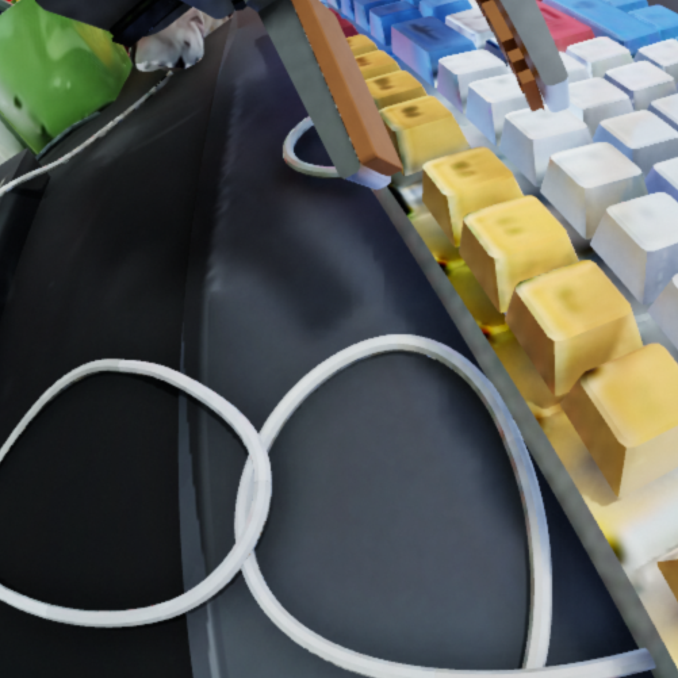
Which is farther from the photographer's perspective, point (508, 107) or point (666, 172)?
point (508, 107)

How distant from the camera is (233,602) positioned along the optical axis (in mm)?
102

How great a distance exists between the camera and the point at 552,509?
0.090 m

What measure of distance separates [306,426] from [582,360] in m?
0.065

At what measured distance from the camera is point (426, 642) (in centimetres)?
8.5

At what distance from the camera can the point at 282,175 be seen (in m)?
0.182

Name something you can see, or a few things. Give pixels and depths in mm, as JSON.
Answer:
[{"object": "white keyboard cable", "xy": [620, 665], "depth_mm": 65}]

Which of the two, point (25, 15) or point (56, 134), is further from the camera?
point (56, 134)

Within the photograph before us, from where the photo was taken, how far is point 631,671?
2.51 inches

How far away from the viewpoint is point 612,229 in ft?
0.273

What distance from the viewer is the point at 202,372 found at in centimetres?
14.2

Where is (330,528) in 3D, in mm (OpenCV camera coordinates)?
(-2, 37, 104)

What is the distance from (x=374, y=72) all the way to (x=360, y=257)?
0.051 m

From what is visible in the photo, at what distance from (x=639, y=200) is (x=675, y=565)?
0.061 m

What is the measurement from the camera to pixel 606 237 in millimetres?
86

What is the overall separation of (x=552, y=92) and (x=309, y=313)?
8.1cm

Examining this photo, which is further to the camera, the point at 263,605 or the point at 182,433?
the point at 182,433

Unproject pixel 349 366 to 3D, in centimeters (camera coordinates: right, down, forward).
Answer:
(0.2, 0.6, 12.5)
